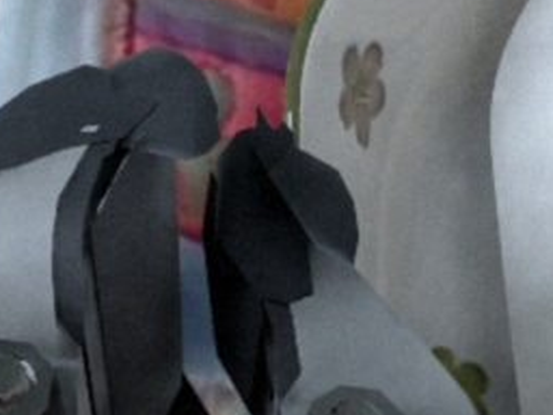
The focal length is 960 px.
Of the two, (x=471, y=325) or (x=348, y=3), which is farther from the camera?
(x=471, y=325)

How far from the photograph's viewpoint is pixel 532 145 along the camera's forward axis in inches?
6.86

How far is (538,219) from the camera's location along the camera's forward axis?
0.557 feet

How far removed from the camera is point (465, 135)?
20.4 centimetres

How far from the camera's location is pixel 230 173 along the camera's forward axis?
0.12 m

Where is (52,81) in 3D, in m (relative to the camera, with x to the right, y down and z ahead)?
(-0.022, -0.013, 0.095)

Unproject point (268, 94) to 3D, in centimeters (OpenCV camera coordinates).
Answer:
(-0.2, -2.3, 19.3)

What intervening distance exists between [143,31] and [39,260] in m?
0.11

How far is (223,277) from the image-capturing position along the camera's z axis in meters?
0.11

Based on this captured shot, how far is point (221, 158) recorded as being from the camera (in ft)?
0.40

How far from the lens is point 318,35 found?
0.16 metres

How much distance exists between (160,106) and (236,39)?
104 mm

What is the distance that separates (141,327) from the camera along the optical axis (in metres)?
0.10

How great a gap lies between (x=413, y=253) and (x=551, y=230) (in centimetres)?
3.2

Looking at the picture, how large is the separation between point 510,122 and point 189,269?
0.07 metres

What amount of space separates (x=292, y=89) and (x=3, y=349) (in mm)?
89

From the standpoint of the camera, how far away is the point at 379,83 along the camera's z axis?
18.2cm

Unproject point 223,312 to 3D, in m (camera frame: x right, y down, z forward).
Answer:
(-0.006, 0.012, 0.113)
